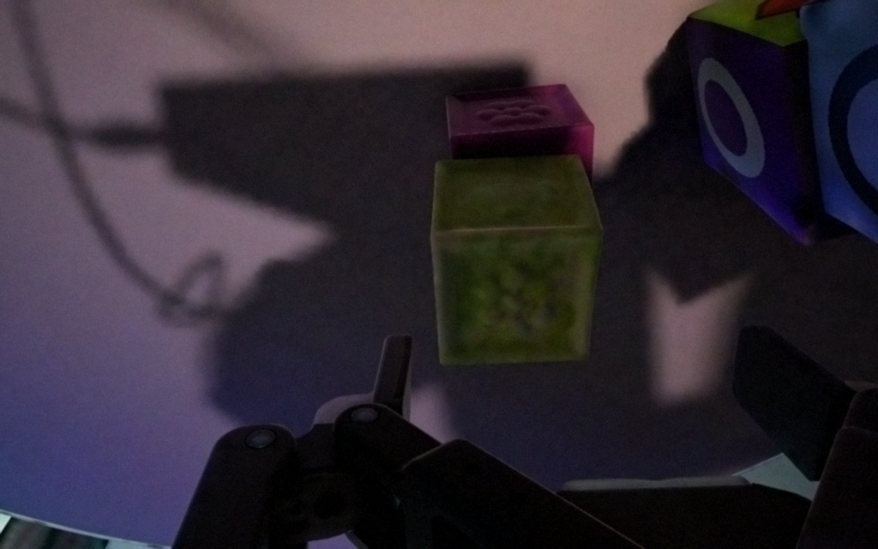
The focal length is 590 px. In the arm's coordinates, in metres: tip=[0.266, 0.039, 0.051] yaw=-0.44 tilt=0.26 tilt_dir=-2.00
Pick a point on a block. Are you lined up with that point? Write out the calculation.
Block: at (507, 244)
Where the gripper would land: (547, 287)
Gap right in the picture ≈ -0.013 m
Gap up in the picture ≈ 0.017 m
Picture right, in the arm's axes = (cos(yaw), sin(yaw)) = (cos(-0.44), sin(-0.44)) = (0.905, -0.426)
Picture up, in the arm's axes = (-sin(yaw), cos(yaw)) = (0.426, 0.905)
Move = gap right × picture right + gap up × picture up = -0.013 × (0.905, -0.426) + 0.017 × (0.426, 0.905) = (-0.005, 0.021) m
New position = tip + move = (0.266, 0.039) + (-0.005, 0.021) = (0.261, 0.060) m
Length of the move = √((-0.005)² + 0.021²) = 0.022 m
Lined up (within 0.02 m)? 0.022 ≥ 0.02, so no
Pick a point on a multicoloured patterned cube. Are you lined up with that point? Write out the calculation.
Multicoloured patterned cube: at (759, 137)
Where the gripper would land: (547, 287)
Gap right in the picture ≈ 0.083 m
Gap up in the picture ≈ 0.030 m
Picture right, in the arm's axes = (cos(yaw), sin(yaw)) = (cos(-0.44), sin(-0.44)) = (0.905, -0.426)
Picture up, in the arm's axes = (-sin(yaw), cos(yaw)) = (0.426, 0.905)
Move = gap right × picture right + gap up × picture up = 0.083 × (0.905, -0.426) + 0.030 × (0.426, 0.905) = (0.088, -0.008) m
New position = tip + move = (0.266, 0.039) + (0.088, -0.008) = (0.354, 0.031) m
Length of the move = √(0.088² + (-0.008)²) = 0.088 m
Lined up (within 0.02 m)? 0.088 ≥ 0.02, so no
